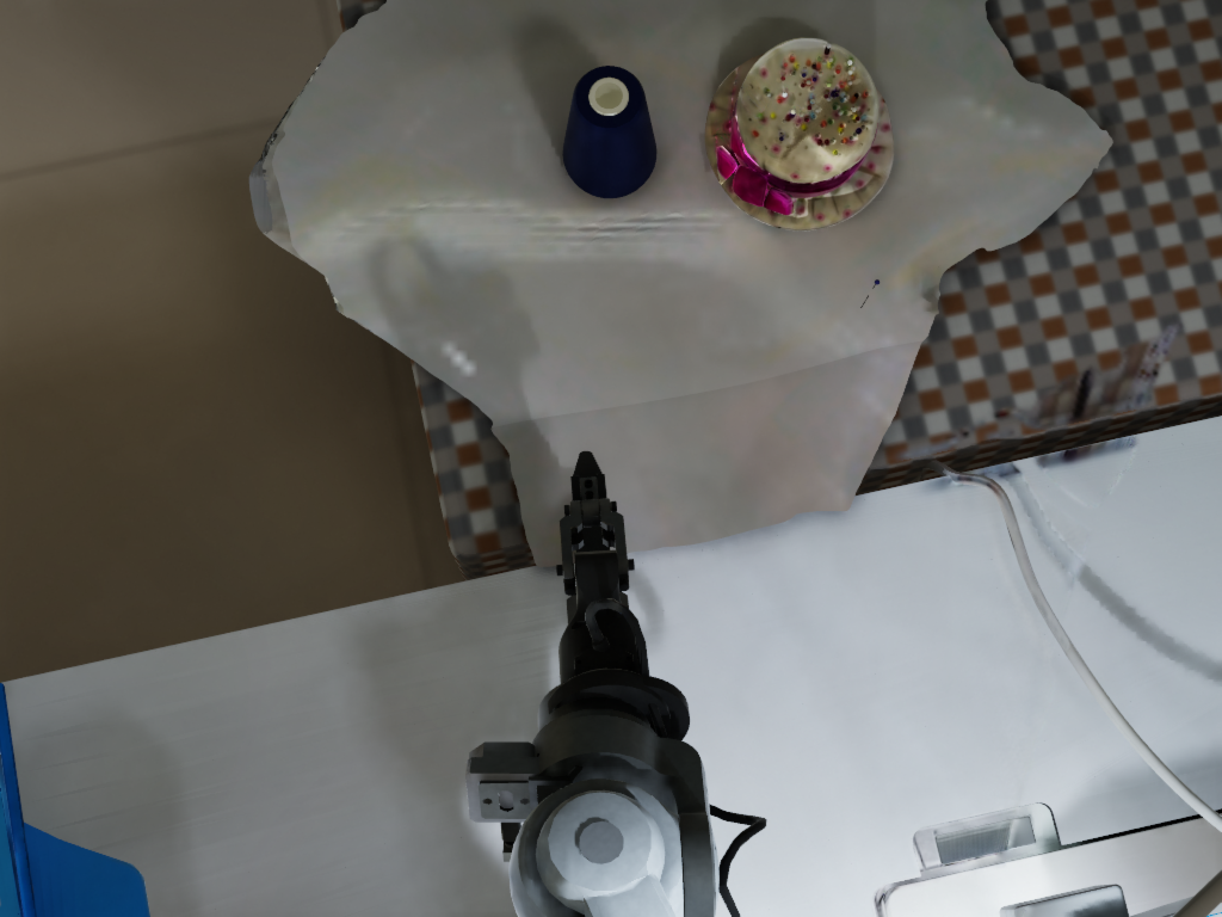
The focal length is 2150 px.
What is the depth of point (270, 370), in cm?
218.2
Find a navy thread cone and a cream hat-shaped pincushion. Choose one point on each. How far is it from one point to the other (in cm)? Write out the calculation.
Navy thread cone: at (599, 155), depth ≈ 131.8 cm
Cream hat-shaped pincushion: at (815, 136), depth ≈ 132.3 cm
Offset across the image ≈ 13.4 cm
Depth offset = 132.3 − 131.8 = 0.5 cm
Total distance = √(offset across the image² + depth offset²) = √(13.4² + 0.5²) = 13.4 cm
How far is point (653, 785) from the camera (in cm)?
113.9
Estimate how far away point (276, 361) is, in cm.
218.4
